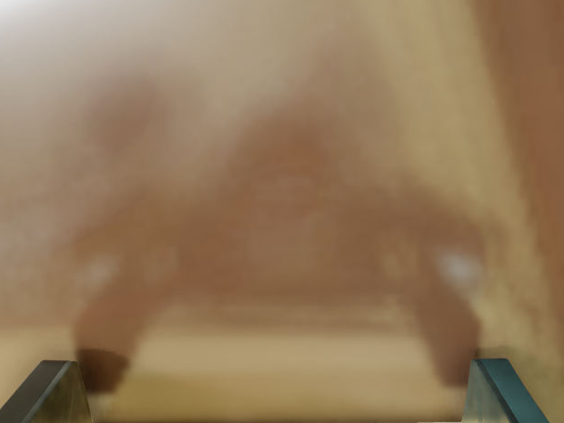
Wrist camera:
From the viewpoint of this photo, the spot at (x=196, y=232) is 3.4 inches away.
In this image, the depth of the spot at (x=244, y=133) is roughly 3.1 inches.
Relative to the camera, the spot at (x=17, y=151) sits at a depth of 3.2 inches.
